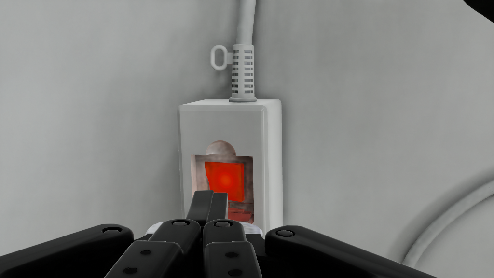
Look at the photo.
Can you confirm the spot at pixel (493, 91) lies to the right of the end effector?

Yes

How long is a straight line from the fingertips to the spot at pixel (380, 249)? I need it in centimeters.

~13.0 centimeters

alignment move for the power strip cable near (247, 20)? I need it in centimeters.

Right: 1.3 centimeters, up: 7.7 centimeters

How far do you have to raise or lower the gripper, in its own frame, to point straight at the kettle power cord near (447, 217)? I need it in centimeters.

Down: 2.5 centimeters

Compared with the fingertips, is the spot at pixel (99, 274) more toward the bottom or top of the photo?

Bottom

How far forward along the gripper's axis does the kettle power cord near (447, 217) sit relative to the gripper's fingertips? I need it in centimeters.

~6.7 centimeters

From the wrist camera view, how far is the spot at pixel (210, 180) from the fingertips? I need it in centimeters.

~7.2 centimeters

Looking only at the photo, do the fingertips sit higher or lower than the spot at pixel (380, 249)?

Higher

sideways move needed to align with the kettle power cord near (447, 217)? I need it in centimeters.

Right: 11.9 centimeters

